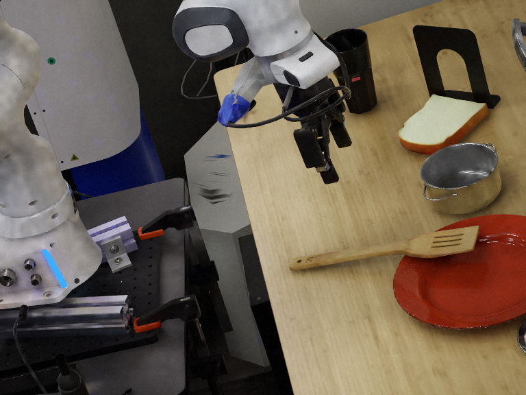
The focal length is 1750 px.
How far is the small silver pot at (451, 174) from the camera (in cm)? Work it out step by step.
Actual size: about 11.5 cm
Edges: (424, 184), (499, 172)
Size in pixels = sqrt((499 - 424)^2 + (184 - 172)^2) = 76 px
Depth = focal length * actual size / size in pixels = 1750 * 11.5 / 76 = 264.8 cm
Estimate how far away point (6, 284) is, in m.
2.705
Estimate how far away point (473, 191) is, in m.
2.615
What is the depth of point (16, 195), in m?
2.638
